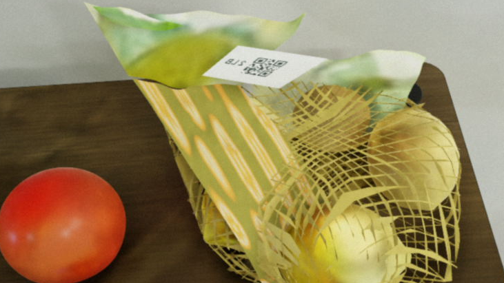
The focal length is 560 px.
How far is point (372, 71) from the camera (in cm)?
31.8
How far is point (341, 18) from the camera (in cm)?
51.1
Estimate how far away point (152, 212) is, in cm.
33.0
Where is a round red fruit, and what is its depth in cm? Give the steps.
Pixel: (49, 212)
Edges: (35, 174), (87, 278)
Size in the image = √((87 - 35)² + (278 - 174)²) = 116 px
True size ≈ 5.9 cm
Depth = focal length · true size / size in the image = 560 · 5.9 / 116 = 28.5 cm
